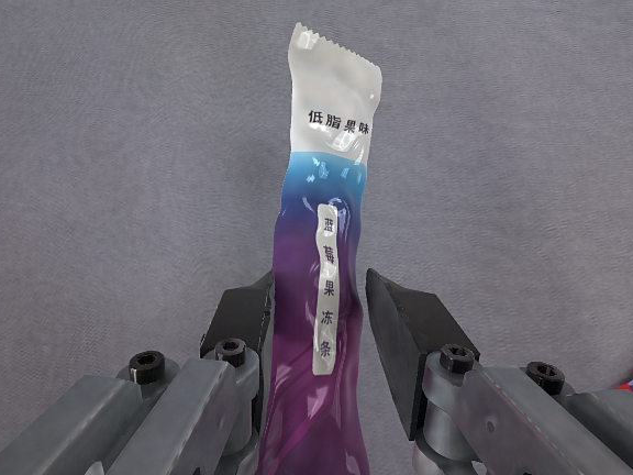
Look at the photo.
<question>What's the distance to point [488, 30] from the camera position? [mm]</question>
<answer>approximately 259 mm</answer>
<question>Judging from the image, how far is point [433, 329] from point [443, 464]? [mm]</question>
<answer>approximately 24 mm</answer>
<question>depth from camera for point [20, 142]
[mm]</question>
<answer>approximately 199 mm</answer>
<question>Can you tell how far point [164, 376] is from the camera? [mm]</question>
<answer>approximately 60 mm</answer>
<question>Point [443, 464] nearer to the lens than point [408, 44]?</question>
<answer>yep</answer>
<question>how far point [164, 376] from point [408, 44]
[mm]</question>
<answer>approximately 253 mm</answer>
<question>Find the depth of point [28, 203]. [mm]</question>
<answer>approximately 191 mm</answer>
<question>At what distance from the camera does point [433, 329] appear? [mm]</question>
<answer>approximately 80 mm</answer>
